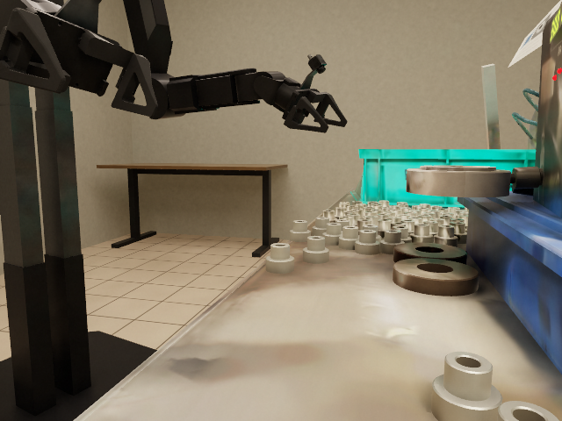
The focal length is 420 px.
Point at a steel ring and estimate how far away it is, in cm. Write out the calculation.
Pixel: (465, 181)
Edges: (458, 165), (458, 197)
Span in the image = 197 - 165 = 32 px
Actual span: about 2.8 cm
Depth = focal length * actual span / span in the image = 420 * 2.8 / 32 = 36.8 cm
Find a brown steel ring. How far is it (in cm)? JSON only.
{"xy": [448, 276], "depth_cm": 35.8}
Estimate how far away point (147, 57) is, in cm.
102.6
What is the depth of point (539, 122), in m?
0.378
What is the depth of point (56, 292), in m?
1.020
